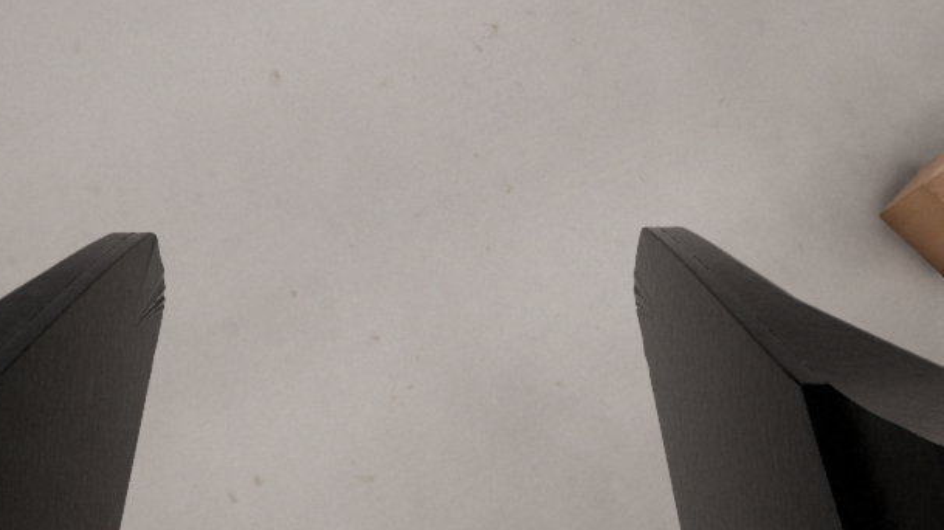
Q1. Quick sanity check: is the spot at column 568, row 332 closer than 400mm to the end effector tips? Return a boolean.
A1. true

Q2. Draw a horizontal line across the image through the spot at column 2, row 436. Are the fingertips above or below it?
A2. above

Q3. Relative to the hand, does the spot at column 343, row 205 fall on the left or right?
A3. left

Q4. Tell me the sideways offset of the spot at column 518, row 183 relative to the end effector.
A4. 34mm right

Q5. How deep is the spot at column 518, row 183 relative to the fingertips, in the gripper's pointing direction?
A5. about 135mm

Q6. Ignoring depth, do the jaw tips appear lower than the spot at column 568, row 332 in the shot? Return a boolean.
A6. false

